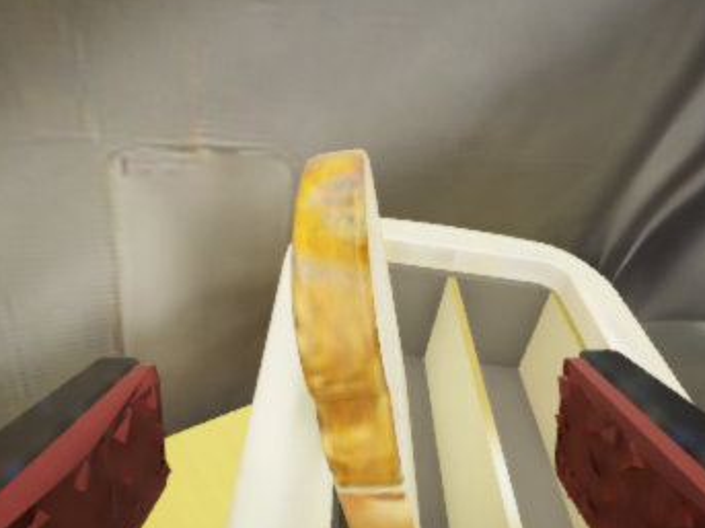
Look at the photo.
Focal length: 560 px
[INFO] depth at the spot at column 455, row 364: 18.7 cm
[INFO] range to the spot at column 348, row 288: 10.2 cm
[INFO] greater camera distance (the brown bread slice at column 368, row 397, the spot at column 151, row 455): the brown bread slice at column 368, row 397
